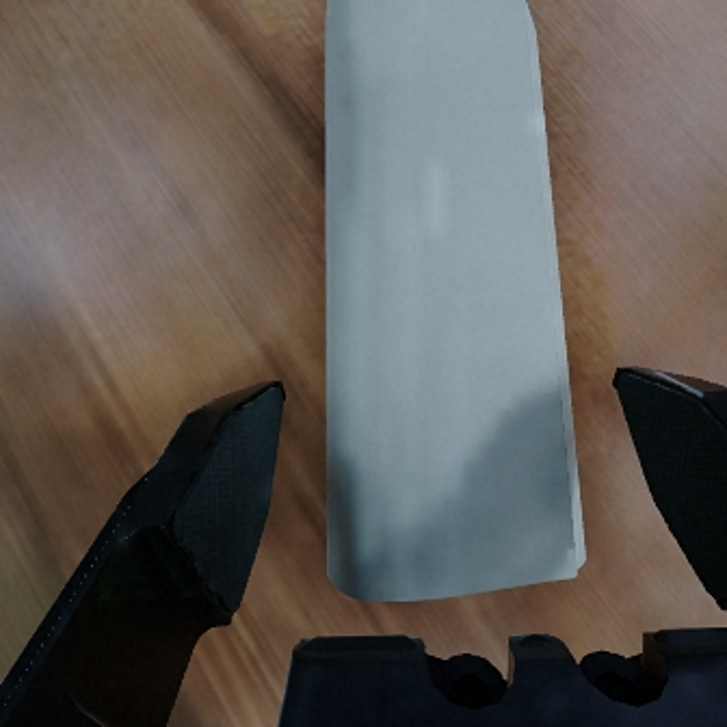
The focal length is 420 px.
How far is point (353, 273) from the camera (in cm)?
9.5
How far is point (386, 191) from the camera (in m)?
0.10
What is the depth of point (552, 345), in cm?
10.3
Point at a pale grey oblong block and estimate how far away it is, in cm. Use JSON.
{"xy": [416, 433], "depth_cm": 8.7}
